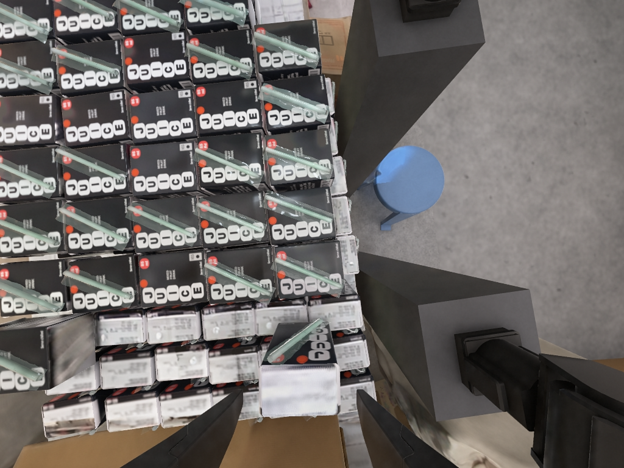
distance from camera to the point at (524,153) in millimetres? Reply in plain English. Approximately 1202 mm.
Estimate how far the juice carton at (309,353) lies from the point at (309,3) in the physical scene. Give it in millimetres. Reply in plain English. Best guess: 1831 mm.
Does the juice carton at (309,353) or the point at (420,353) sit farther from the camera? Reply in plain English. The more distant is the point at (420,353).
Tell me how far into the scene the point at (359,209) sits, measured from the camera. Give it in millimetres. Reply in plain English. The depth is 1198 mm.
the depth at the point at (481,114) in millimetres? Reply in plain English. Approximately 1200 mm.
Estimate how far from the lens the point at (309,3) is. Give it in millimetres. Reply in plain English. Roughly 1175 mm from the viewpoint.
